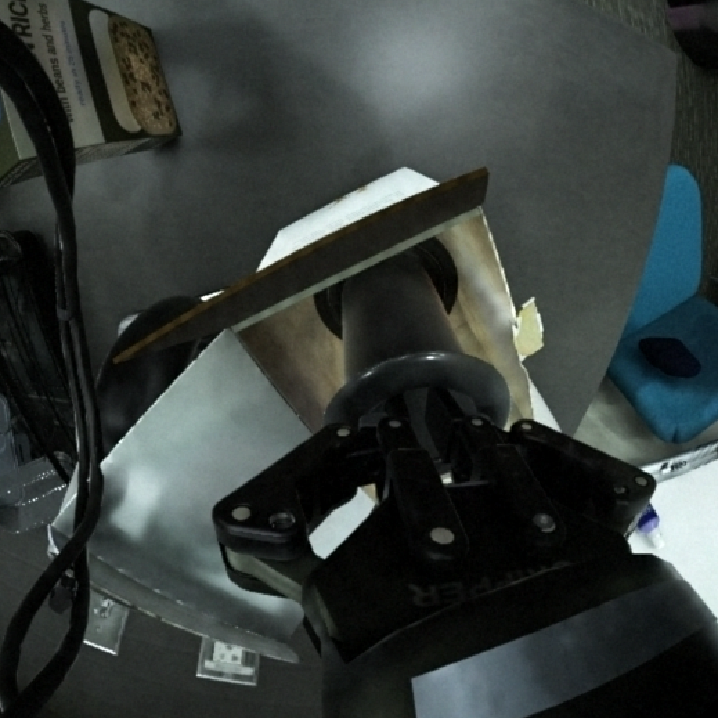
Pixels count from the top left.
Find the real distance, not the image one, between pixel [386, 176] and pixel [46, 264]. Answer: approximately 34.8 centimetres
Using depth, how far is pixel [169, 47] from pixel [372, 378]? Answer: approximately 28.8 centimetres
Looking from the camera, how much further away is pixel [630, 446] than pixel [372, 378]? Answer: approximately 64.2 centimetres
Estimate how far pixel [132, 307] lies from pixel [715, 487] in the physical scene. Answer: approximately 126.8 centimetres
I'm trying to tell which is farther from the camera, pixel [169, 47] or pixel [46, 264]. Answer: pixel [46, 264]
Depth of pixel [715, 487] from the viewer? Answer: approximately 58.7 centimetres
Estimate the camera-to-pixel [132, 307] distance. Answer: approximately 30.4 centimetres
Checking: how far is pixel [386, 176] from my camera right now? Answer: approximately 25.0 centimetres
